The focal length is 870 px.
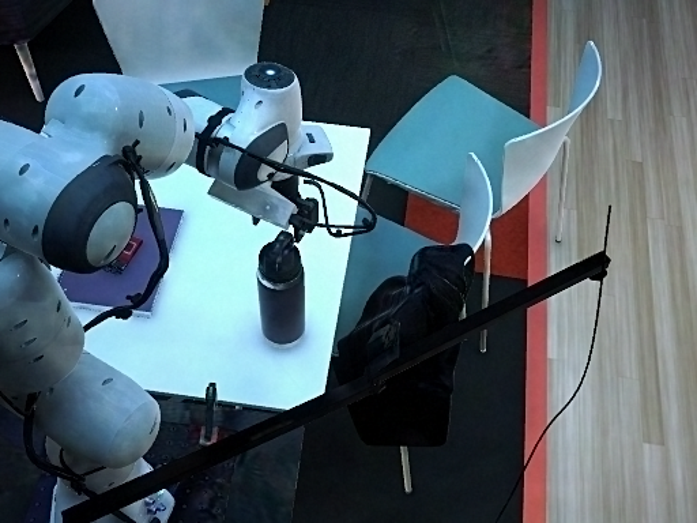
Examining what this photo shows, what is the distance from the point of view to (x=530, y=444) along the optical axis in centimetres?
238.4

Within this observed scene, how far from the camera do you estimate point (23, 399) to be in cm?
103.3

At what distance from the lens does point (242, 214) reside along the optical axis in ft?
6.215

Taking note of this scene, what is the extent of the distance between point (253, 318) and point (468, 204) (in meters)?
0.588

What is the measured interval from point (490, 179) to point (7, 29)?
168.6 cm

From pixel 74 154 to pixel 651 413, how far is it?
204.7 cm

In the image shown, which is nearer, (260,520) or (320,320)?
(260,520)

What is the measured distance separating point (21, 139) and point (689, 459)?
82.22 inches

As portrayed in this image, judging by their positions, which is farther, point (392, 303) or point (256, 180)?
point (392, 303)

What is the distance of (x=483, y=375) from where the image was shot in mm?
2519

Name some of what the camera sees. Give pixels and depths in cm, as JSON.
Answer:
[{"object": "water bottle", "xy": [275, 303], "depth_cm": 156.6}, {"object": "chair", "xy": [449, 115], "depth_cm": 247.6}]

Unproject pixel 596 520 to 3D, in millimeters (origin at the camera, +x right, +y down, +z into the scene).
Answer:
(644, 672, 2263)

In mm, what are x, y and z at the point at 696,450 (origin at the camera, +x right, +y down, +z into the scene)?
(954, 517, 2396)

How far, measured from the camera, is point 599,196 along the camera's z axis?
2962 millimetres

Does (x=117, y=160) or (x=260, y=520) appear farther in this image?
(x=260, y=520)

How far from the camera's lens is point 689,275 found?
9.077 feet

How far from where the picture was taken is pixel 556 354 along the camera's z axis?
8.429 feet

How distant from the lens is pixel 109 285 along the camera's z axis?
1.754 metres
